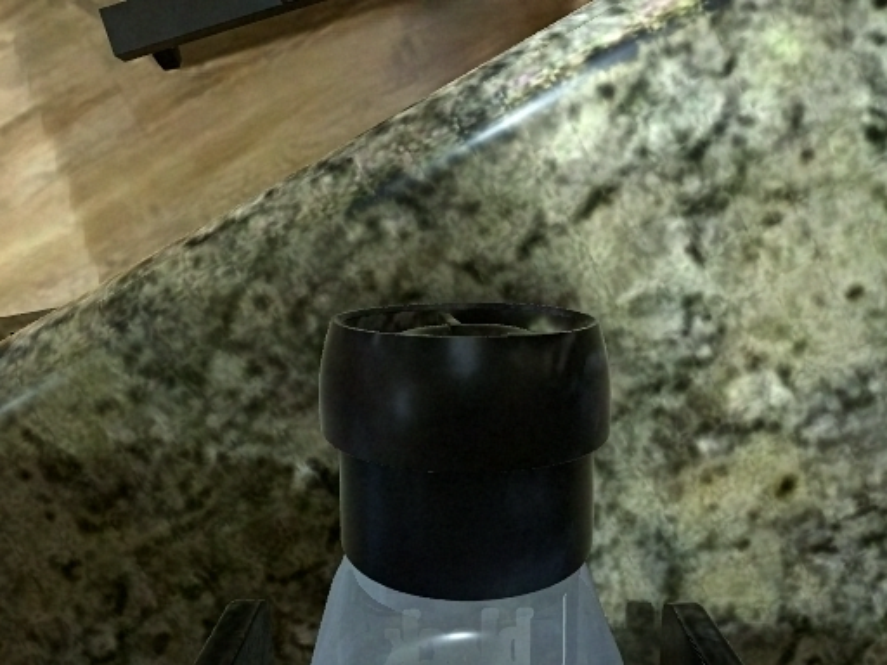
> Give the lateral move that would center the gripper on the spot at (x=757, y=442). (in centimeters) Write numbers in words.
seven centimetres right
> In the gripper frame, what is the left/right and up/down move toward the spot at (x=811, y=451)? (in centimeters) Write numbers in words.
eight centimetres right, three centimetres up
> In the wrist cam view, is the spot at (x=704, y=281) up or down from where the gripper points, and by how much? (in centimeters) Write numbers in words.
seven centimetres up
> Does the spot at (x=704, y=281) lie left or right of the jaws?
right
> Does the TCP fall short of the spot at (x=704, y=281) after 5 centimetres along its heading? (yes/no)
no
